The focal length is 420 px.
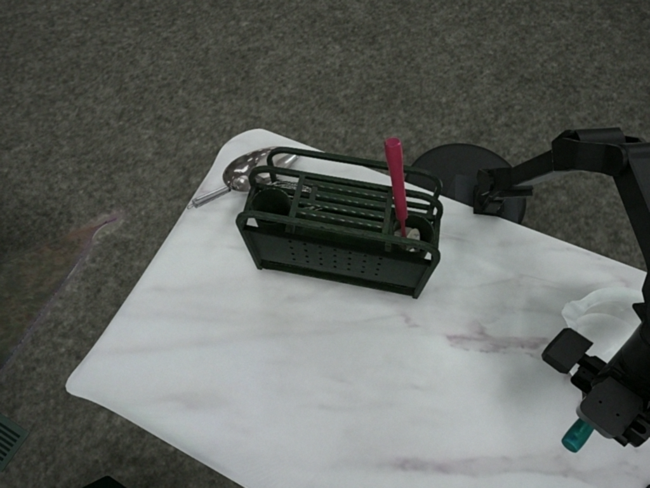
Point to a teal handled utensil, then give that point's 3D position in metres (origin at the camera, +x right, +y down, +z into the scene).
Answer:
[579,428], at (0.351, 0.254, 0.579)

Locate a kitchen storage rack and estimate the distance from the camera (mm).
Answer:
(355, 208), 666 mm

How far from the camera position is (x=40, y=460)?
4.625 ft

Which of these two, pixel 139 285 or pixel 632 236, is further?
pixel 632 236

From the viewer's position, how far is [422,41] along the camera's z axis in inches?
84.18

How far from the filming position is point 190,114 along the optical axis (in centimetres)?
198.8

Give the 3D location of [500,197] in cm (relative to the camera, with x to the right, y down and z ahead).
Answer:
(33.6, -8.9, 80.4)

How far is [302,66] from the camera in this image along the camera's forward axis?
209.2 centimetres

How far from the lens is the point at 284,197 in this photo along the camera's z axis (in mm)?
766

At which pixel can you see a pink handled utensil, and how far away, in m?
(397,166), 0.615 m

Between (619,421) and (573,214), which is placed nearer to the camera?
(619,421)

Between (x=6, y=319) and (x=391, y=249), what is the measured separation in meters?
1.613

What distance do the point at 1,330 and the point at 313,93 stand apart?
1.629 metres

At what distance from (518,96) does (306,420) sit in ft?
6.012

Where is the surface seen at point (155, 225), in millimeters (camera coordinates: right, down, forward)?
(-709, -78, 1756)

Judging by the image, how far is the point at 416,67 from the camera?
81.50 inches

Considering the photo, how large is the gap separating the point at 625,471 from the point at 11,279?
2024 mm

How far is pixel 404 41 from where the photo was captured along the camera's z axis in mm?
2142

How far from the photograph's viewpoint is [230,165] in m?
0.970

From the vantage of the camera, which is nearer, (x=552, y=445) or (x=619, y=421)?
(x=619, y=421)
